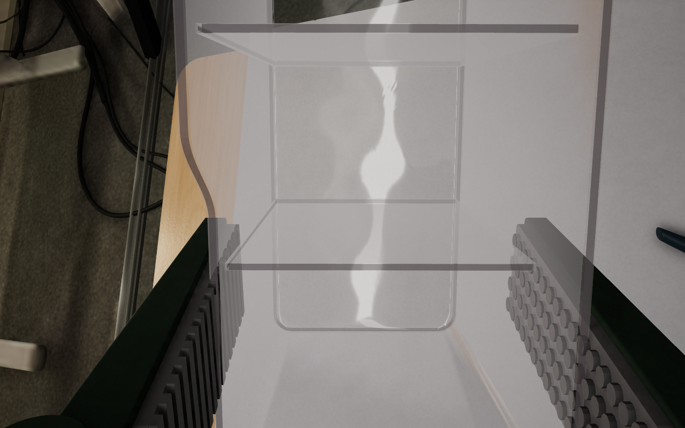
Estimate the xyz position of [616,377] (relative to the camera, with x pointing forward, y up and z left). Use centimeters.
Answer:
(8.8, -2.3, -3.8)

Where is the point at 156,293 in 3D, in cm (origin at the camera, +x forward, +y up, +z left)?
(10.6, -1.3, 3.1)

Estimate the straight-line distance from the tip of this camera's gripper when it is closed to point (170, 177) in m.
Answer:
0.485

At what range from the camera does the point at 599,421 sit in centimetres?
9.4

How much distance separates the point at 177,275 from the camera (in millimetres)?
113

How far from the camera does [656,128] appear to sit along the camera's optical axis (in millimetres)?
399

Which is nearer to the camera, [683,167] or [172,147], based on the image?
[683,167]

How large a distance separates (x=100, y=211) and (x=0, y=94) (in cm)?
57.7

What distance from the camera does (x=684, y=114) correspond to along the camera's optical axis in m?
0.393

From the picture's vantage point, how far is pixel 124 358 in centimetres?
8.9

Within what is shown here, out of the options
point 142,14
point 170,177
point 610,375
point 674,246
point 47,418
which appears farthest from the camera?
point 142,14

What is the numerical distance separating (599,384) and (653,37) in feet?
1.260

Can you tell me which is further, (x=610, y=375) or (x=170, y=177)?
(x=170, y=177)

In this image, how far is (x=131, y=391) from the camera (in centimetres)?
8.2

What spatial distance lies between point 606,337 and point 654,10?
1.273ft

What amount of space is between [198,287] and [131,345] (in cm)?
2.0

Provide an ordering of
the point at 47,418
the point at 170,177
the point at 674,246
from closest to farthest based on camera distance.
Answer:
1. the point at 47,418
2. the point at 674,246
3. the point at 170,177

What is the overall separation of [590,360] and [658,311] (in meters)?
0.322

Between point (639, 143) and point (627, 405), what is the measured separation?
1.177ft

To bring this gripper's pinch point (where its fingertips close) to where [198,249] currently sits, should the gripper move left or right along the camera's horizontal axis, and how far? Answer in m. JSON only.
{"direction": "left", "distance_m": 0.035}

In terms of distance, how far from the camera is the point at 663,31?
40.9 centimetres

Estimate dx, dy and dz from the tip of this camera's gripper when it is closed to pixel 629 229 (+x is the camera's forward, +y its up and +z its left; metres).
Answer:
(0.249, 0.001, -0.170)

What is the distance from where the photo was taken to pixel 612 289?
10.8 cm

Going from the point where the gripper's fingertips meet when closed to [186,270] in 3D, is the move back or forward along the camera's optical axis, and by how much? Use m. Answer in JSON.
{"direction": "back", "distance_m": 0.031}

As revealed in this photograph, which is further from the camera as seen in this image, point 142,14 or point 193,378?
point 142,14

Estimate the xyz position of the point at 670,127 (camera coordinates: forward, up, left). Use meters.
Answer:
(0.395, 0.054, -0.204)

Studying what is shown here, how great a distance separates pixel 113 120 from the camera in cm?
153.7
